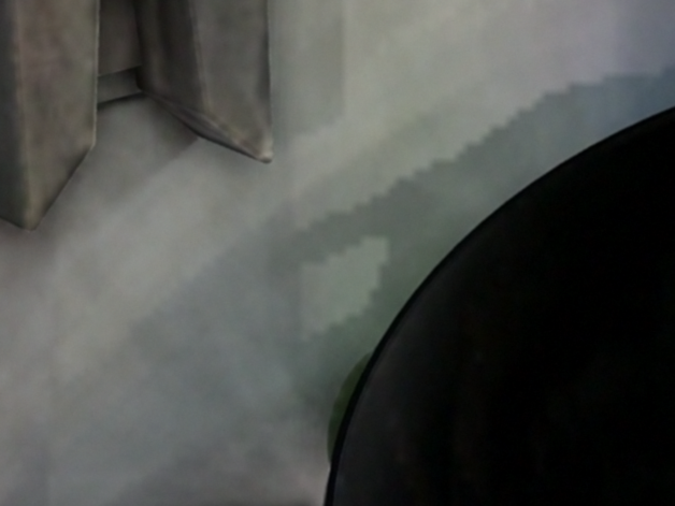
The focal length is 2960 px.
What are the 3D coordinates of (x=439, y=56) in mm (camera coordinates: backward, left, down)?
(-481, -16, -32)

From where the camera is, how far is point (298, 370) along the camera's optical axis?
1.577 feet

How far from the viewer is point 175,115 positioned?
44.7 cm

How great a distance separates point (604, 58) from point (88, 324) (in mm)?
109

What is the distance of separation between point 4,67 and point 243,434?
3.61 inches

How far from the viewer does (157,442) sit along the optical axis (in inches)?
18.35

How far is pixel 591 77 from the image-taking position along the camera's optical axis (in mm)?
505

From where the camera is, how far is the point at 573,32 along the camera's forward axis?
19.65 inches

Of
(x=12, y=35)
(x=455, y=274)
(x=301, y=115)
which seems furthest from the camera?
(x=301, y=115)

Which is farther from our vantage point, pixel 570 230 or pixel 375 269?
pixel 375 269

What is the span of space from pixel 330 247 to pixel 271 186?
1.8cm

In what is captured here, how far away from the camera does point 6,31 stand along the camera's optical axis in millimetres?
408

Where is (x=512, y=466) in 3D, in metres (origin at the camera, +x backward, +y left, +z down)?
(-0.452, -0.027, 0.033)

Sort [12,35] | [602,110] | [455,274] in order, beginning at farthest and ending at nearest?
1. [602,110]
2. [455,274]
3. [12,35]

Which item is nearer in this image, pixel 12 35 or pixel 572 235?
pixel 12 35

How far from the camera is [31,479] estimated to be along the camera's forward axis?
0.452m

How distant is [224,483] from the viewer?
477 millimetres

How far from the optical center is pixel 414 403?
434mm

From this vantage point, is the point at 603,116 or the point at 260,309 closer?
the point at 260,309

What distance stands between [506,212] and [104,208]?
2.38 inches

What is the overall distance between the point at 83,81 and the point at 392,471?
72 millimetres

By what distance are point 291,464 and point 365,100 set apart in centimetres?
6.1

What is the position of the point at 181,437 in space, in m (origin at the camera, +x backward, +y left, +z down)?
(-0.469, 0.025, 0.029)
